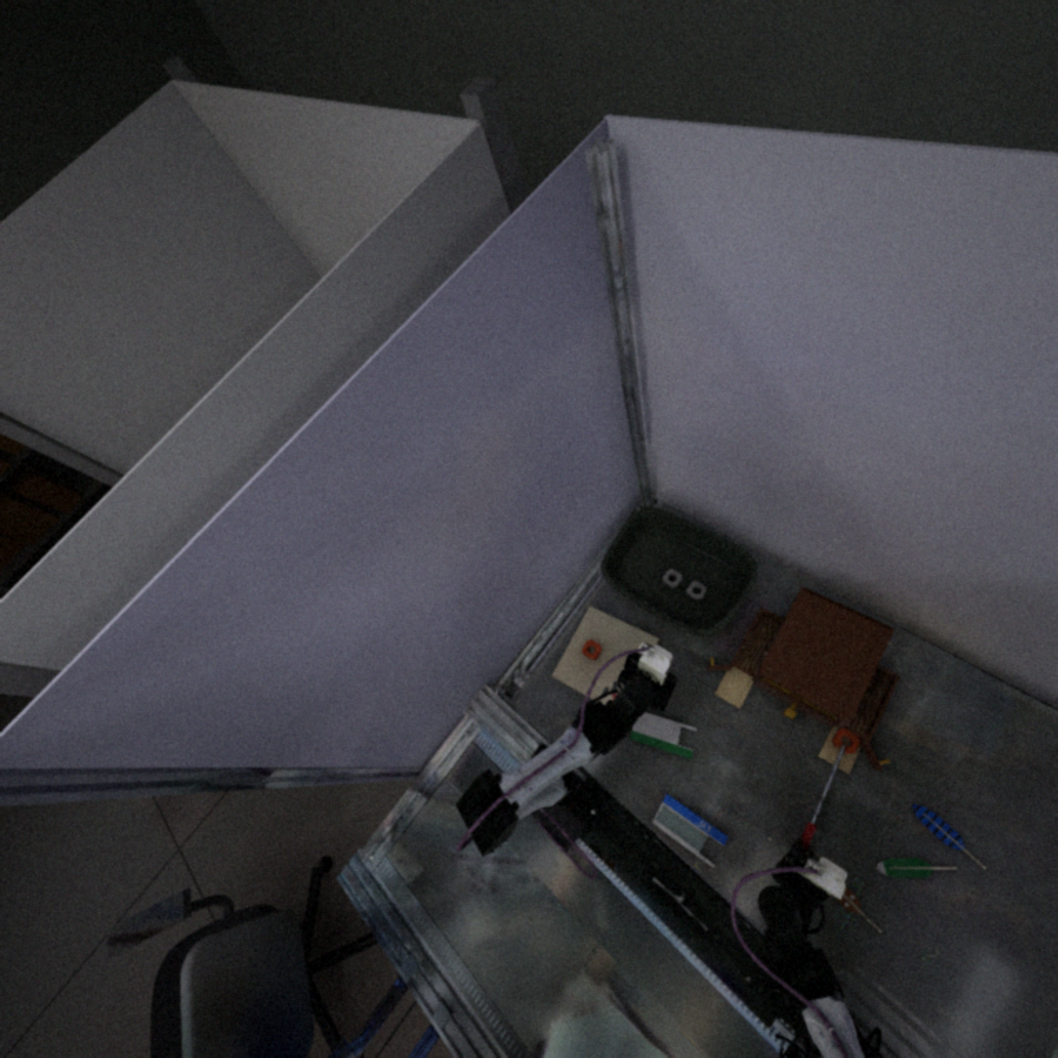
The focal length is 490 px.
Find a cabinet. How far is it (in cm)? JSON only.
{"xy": [843, 689], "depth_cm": 98.9}
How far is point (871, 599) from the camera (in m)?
1.179
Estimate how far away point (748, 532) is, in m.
1.309
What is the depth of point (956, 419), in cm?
66.3
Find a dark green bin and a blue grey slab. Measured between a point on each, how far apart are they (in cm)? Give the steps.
Dark green bin: at (631, 562), depth ≈ 134.6 cm
Blue grey slab: at (693, 839), depth ≈ 104.0 cm
Difference in the image plane ≈ 57.3 cm
Depth difference = 134.6 - 104.0 = 30.6 cm
Straight-line distance = sqrt(difference in the image plane^2 + depth difference^2) = sqrt(57.3^2 + 30.6^2) = 65.0 cm
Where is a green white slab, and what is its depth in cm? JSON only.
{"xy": [668, 729], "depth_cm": 114.1}
